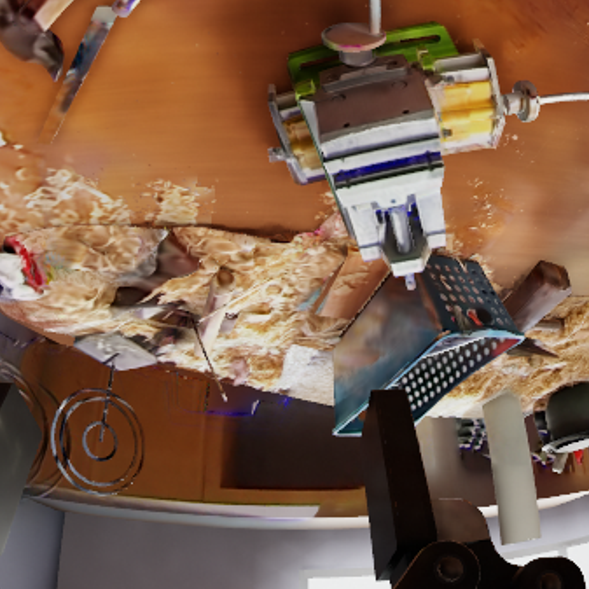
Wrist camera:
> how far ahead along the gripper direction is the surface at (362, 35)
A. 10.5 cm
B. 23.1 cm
B
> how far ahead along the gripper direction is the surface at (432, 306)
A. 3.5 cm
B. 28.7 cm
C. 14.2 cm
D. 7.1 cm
B
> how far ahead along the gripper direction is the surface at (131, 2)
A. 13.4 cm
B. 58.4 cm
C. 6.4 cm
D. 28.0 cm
D
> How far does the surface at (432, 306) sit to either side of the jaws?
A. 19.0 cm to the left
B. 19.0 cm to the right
B
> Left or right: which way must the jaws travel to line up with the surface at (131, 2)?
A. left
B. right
A
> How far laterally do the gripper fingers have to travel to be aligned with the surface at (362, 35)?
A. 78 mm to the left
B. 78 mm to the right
B
